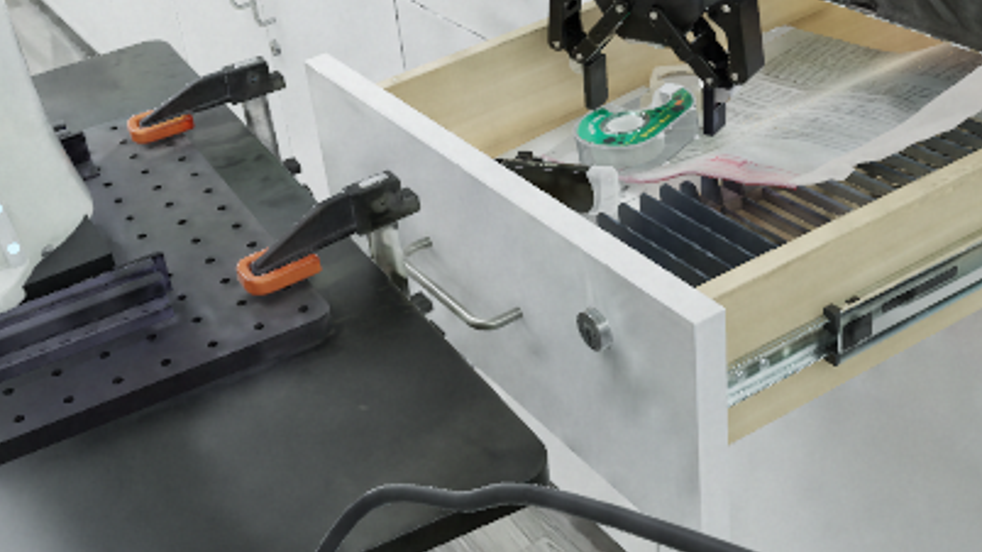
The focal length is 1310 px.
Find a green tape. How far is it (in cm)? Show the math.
Location: (638, 133)
Endpoints: (579, 154), (695, 114)
Span in pixels = sqrt((695 - 579)**2 + (154 - 114)**2) = 123 px
Actual span ~ 8.6 cm
Depth = focal length * actual span / span in pixels = 1310 * 8.6 / 123 = 91.6 cm
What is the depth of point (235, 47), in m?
2.008
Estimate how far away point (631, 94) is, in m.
1.017
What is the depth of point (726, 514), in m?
0.672
